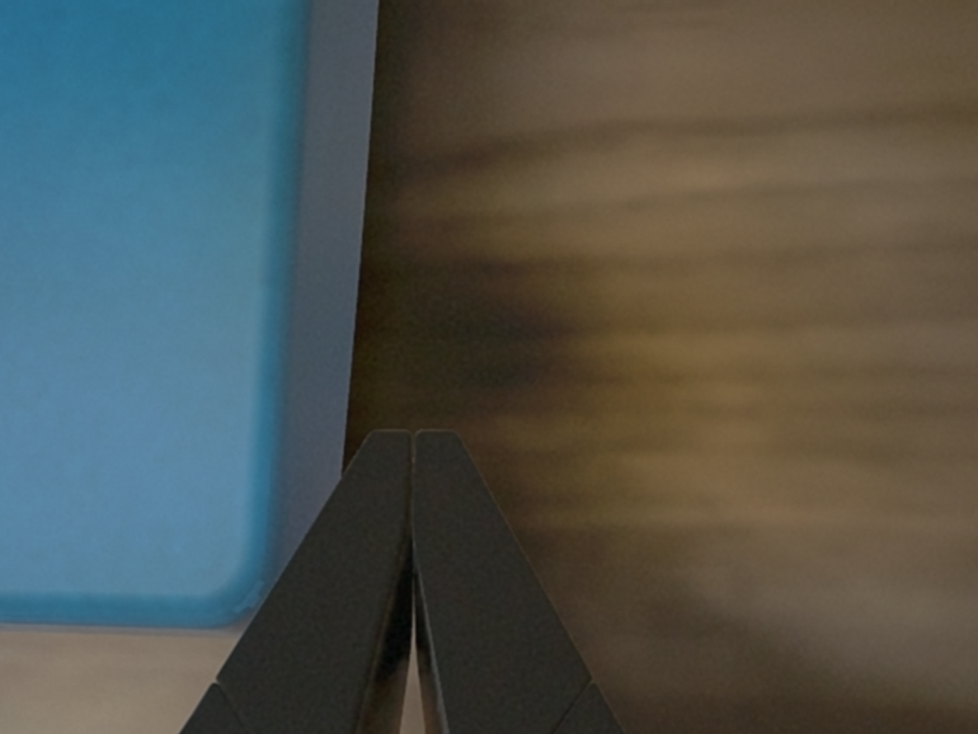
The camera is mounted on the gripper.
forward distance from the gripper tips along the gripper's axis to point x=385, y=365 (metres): 0.027
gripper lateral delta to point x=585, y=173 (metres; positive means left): -0.022
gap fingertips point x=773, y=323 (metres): 0.051
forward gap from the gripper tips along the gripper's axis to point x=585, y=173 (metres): 0.047
